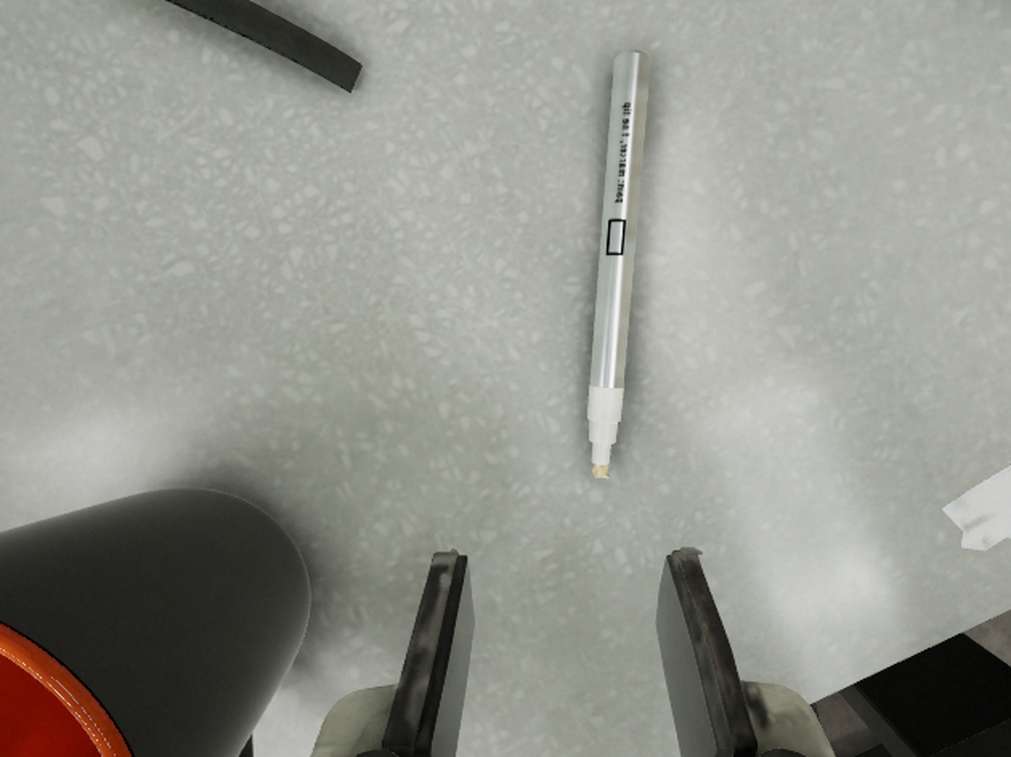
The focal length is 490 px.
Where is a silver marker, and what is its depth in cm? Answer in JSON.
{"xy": [607, 379], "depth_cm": 14.9}
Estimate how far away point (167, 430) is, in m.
0.160
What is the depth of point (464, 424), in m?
0.162
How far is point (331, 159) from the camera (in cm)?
15.2
